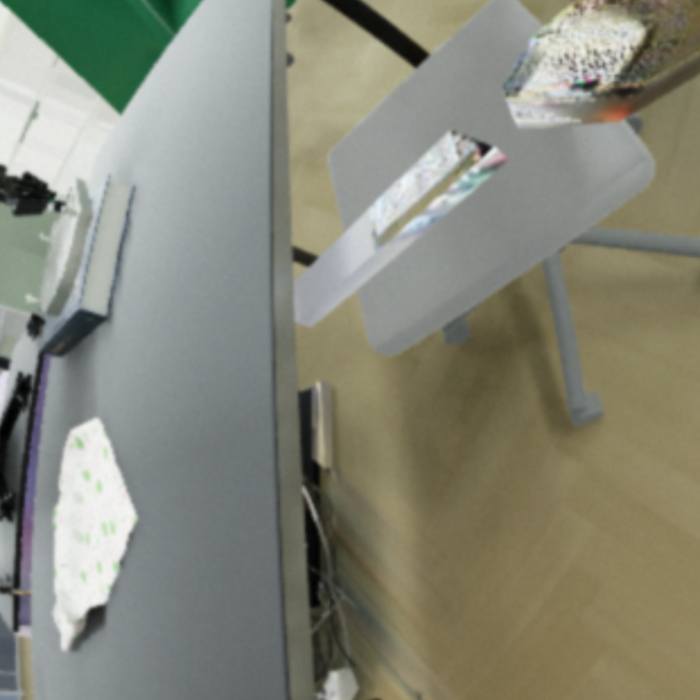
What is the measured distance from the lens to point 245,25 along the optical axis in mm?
517

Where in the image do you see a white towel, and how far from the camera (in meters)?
[91,477], 0.529 meters

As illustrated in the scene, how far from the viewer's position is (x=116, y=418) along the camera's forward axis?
19.89 inches

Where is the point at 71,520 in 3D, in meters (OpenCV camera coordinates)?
(-0.313, 0.206, 0.522)

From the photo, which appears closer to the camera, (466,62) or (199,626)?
(199,626)

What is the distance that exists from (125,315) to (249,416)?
0.312 metres

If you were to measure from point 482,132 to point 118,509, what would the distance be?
607mm

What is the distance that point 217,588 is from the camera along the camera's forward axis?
308 millimetres

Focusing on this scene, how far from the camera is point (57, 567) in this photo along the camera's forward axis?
0.506 meters

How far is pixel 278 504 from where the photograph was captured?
28.4 centimetres

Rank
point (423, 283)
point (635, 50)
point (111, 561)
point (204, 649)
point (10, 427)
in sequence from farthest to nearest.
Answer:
point (10, 427) → point (423, 283) → point (111, 561) → point (204, 649) → point (635, 50)

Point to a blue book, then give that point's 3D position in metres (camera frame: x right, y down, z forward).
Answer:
[114,206], at (-0.323, -0.190, 0.643)

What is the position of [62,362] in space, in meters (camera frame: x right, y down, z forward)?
(-0.466, 0.032, 0.764)

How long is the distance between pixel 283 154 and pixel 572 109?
224mm

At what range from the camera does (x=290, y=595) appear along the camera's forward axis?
267 millimetres

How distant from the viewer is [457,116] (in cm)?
65.9

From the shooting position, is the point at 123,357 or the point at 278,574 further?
the point at 123,357

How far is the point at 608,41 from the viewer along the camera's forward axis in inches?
9.73

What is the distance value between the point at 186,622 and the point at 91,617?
9.02 inches
